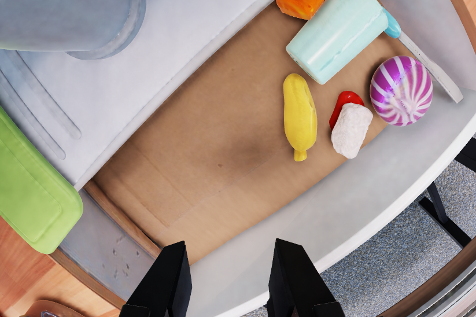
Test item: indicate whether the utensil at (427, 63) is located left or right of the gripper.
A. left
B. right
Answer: B. right
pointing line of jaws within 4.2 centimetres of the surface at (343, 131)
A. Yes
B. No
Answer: B. No
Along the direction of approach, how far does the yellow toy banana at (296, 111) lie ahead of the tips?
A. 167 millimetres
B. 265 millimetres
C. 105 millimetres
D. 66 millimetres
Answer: C. 105 millimetres
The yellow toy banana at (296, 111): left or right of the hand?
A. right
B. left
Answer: A. right
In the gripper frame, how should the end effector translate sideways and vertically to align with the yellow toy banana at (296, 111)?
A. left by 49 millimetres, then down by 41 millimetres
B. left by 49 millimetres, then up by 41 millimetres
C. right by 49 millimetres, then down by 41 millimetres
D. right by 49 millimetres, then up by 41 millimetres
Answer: D. right by 49 millimetres, then up by 41 millimetres
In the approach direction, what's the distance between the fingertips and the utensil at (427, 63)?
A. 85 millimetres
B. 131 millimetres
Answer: A. 85 millimetres
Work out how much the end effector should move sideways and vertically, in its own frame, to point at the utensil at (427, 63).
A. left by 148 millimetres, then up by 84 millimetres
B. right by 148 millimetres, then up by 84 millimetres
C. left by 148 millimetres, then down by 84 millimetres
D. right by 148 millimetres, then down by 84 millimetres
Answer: B. right by 148 millimetres, then up by 84 millimetres
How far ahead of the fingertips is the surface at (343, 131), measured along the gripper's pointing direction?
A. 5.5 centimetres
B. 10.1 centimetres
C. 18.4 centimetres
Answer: B. 10.1 centimetres
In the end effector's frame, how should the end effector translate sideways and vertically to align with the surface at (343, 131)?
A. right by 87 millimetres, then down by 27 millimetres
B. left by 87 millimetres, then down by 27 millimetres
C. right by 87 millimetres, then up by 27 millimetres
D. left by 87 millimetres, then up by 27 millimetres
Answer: C. right by 87 millimetres, then up by 27 millimetres
